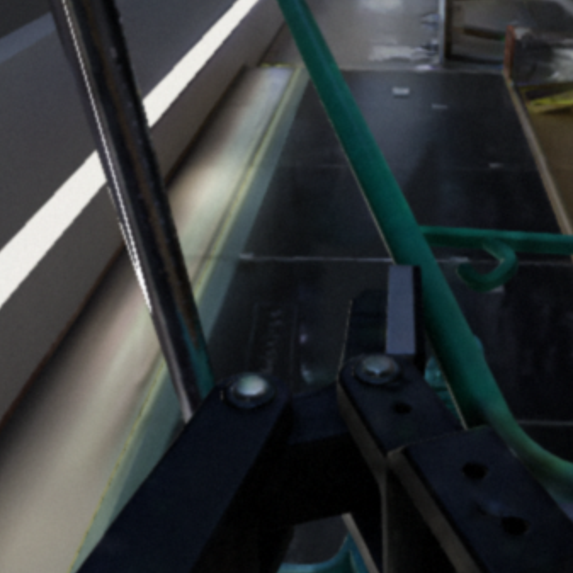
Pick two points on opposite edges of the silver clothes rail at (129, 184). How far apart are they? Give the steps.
Actual size ~ 2.5 cm
Endpoints: (108, 191), (161, 175)
Size in the image = sqrt((161 - 108)**2 + (191 - 175)**2) = 55 px
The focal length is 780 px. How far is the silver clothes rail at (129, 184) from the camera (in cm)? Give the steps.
Depth = focal length * actual size / size in the image = 780 * 2.5 / 55 = 35.5 cm
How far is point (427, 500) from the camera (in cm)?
8.5
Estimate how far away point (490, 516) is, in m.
0.081
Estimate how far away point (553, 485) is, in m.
0.129
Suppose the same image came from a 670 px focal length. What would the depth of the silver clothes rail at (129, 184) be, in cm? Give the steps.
Depth = focal length * actual size / size in the image = 670 * 2.5 / 55 = 30.5 cm
